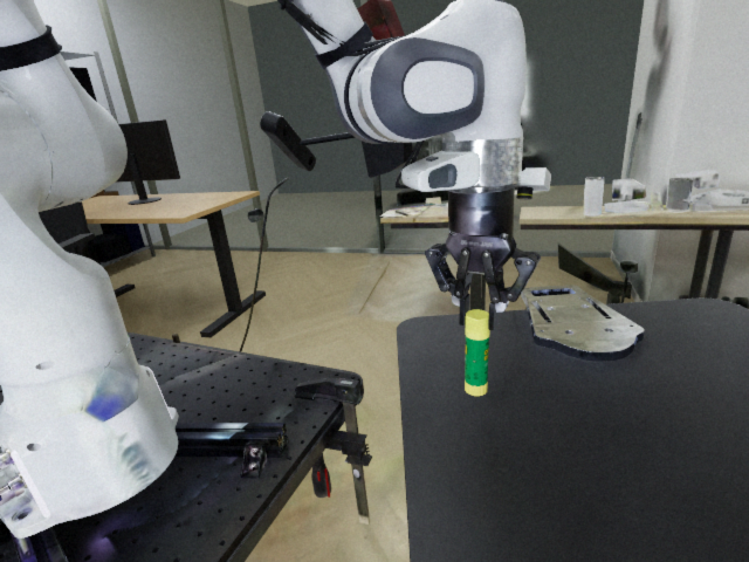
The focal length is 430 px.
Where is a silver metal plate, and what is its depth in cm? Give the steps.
Pixel: (599, 334)
Endpoints: (525, 305), (637, 342)
Size in the image = √((637 − 525)² + (342 − 305)²) = 118 px
Actual size ≈ 21.4 cm
Depth = focal length × actual size / size in the image = 430 × 21.4 / 118 = 78.0 cm
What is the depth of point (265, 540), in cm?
127.6
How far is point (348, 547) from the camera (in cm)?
123.3
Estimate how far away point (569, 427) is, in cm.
58.2
